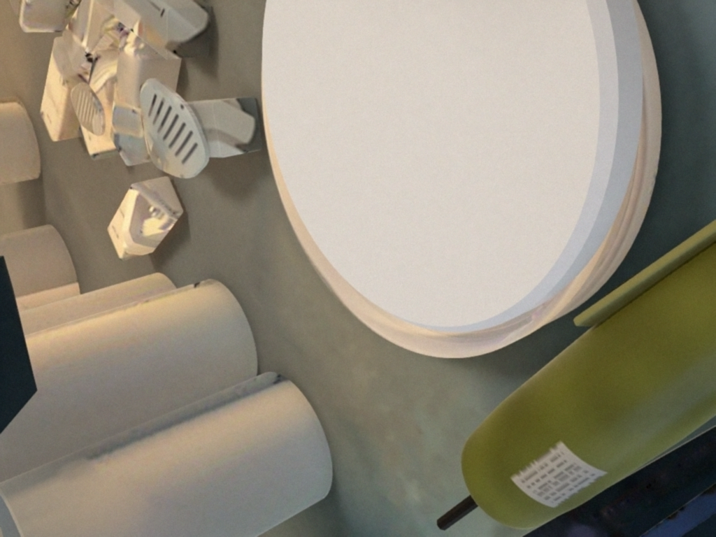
### What's the straight distance from the cream angular block @ <140, 231> over to point <644, 149> (cm)? Answer in JSON.
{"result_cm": 37.7}

### Depth of point <305, 100> from the viewer (cm)? Answer in JSON.
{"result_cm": 28.7}

### Is the slotted oval disc @ <182, 130> nearer than 70 cm to the camera or not? Answer in JSON.
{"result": true}

### From where this photo was taken, how far away is the green electric screwdriver @ <666, 366> (cm)? Answer in JSON.
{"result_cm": 19.5}

